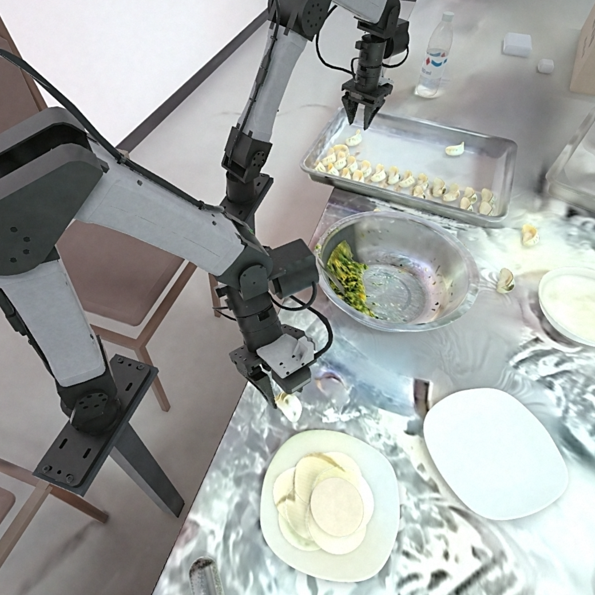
1. Work out how far the rolling pin @ (205,582) is from pixel (457,153). I need it in cm. Reply in plain English.
My estimate is 109.7 centimetres.
2. the depth at pixel (385,165) in cm? Reply in plain English.
About 109.0 centimetres.
3. Say which is more distant from the camera: the rolling pin @ (205,582) or pixel (326,478). Reply in plain English.
I think pixel (326,478).
